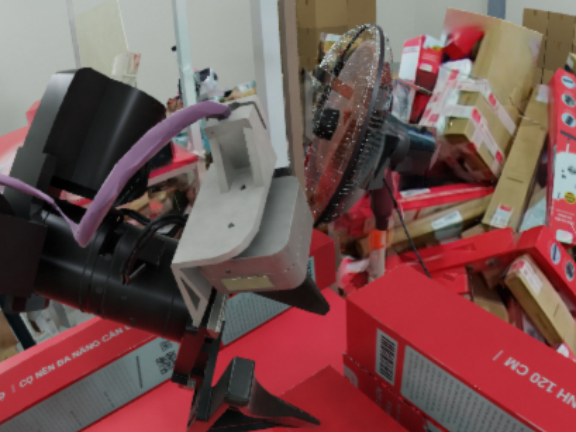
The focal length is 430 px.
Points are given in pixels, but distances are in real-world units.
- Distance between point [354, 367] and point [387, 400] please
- 51 mm
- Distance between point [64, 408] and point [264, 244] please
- 423 mm
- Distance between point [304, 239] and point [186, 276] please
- 49 mm
